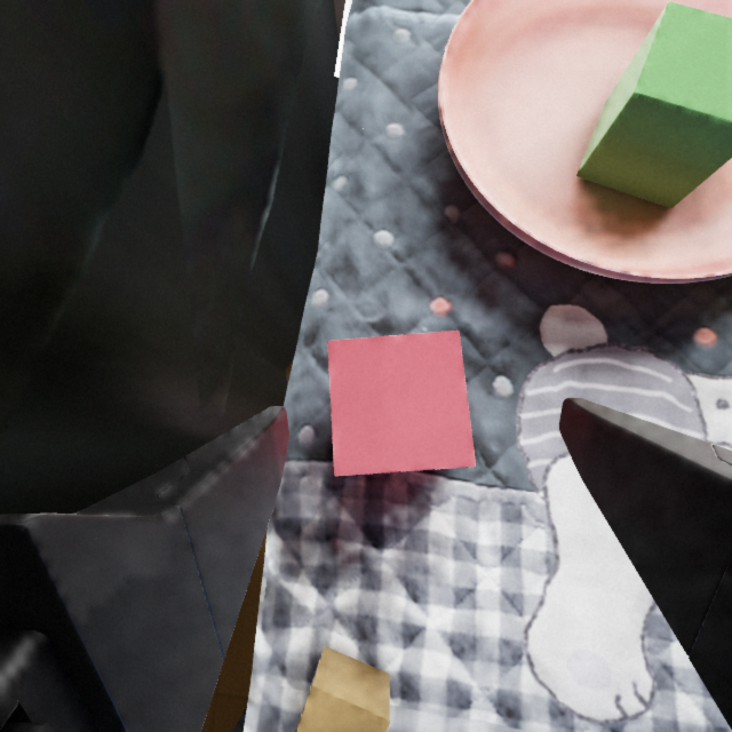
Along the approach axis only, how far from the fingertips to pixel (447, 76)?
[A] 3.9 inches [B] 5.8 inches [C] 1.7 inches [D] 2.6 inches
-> [B] 5.8 inches
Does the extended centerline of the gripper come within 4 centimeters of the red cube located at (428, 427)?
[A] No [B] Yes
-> [B] Yes
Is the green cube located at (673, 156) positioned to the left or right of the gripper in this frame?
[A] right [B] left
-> [A] right
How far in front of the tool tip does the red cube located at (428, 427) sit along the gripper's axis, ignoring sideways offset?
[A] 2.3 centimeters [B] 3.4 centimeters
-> [A] 2.3 centimeters
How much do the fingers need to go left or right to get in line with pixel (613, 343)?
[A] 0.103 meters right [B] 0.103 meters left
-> [A] 0.103 meters right
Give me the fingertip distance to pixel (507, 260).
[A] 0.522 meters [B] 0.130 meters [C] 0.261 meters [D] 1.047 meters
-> [B] 0.130 meters
